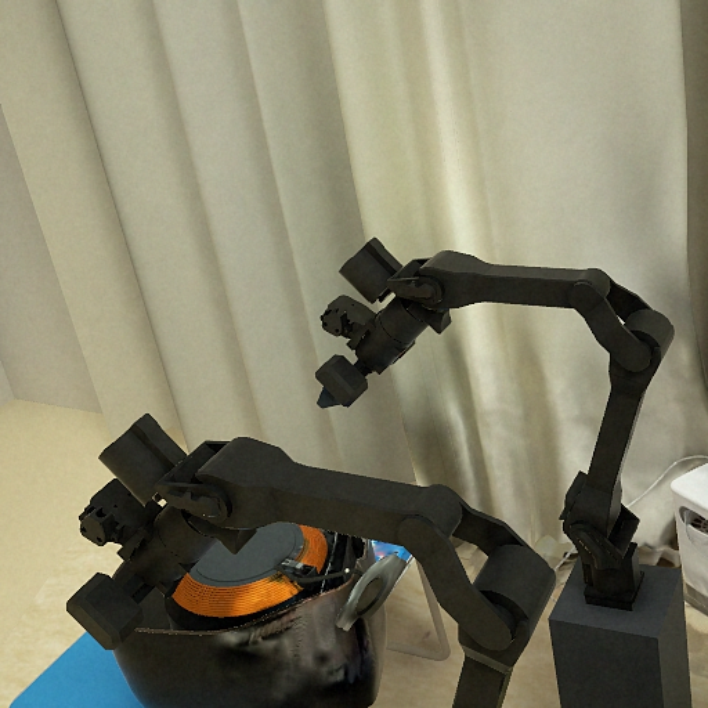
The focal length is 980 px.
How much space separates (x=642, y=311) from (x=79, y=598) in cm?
68.3

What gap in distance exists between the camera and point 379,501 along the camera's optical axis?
0.766 meters

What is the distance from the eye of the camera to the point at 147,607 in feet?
4.188

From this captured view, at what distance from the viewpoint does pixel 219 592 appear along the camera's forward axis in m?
1.140

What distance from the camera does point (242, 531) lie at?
0.869 metres

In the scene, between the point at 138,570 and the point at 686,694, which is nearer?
the point at 138,570

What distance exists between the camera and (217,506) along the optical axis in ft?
2.671

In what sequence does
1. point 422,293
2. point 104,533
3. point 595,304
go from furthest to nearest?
point 422,293 → point 595,304 → point 104,533

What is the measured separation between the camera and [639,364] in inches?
42.87

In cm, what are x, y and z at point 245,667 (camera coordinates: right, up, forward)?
(-12.3, -35.5, 111.5)

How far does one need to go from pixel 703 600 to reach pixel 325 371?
827 mm

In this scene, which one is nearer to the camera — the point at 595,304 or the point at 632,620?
the point at 595,304

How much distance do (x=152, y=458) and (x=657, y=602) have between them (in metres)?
0.729

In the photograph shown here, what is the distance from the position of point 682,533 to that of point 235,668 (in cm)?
82.8

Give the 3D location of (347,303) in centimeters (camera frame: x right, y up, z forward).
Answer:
(-0.8, 6.7, 130.8)

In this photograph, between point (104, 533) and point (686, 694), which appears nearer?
point (104, 533)

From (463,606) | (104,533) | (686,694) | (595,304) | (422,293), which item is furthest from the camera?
(686,694)

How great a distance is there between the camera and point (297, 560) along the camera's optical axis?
116.7cm

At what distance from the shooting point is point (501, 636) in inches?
28.64

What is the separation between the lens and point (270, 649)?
1106 mm

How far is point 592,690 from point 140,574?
2.219ft

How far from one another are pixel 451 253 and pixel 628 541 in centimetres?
42.5

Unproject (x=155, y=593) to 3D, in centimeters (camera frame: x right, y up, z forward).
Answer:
(-26.3, -31.8, 130.1)
